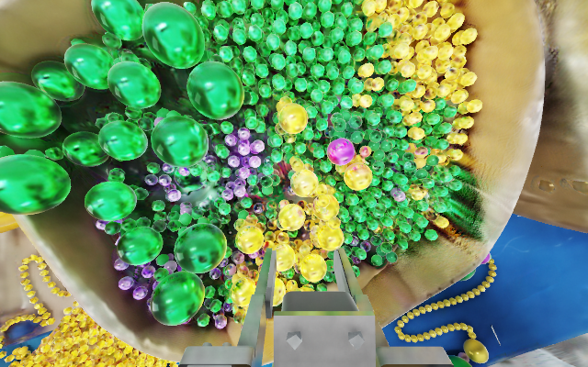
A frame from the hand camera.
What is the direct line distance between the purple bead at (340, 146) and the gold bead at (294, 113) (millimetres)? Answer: 58 millimetres or so.
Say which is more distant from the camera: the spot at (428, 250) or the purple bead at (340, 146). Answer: The spot at (428, 250) is deeper.
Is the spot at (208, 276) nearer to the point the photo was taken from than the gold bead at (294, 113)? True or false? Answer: False
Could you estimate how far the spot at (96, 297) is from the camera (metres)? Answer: Close to 0.211 metres.
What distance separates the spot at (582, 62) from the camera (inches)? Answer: It's about 6.6 inches away.
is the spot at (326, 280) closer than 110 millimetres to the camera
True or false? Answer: False
